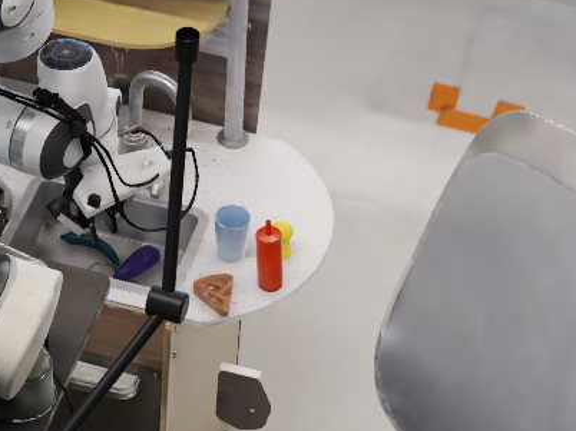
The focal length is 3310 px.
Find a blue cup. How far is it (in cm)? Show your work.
Position in the image: (231, 218)
Edge pixels: (232, 204), (232, 261)
Apparent span = 261 - 204 = 57 px
Real span: about 7.6 cm
Distance = focal length * real span / apparent span = 3310 * 7.6 / 57 = 441.3 cm
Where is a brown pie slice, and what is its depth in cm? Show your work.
Position in the image: (219, 289)
Edge pixels: (195, 294), (232, 294)
Apparent span = 232 - 195 = 37 px
Real span: about 4.9 cm
Distance = focal length * real span / apparent span = 3310 * 4.9 / 37 = 438.4 cm
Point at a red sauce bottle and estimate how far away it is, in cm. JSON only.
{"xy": [270, 252], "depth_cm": 431.2}
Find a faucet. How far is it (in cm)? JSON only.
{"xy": [165, 86], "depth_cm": 437.8}
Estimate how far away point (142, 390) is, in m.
4.429
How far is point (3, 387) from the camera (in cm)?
385.9
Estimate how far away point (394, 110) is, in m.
5.515
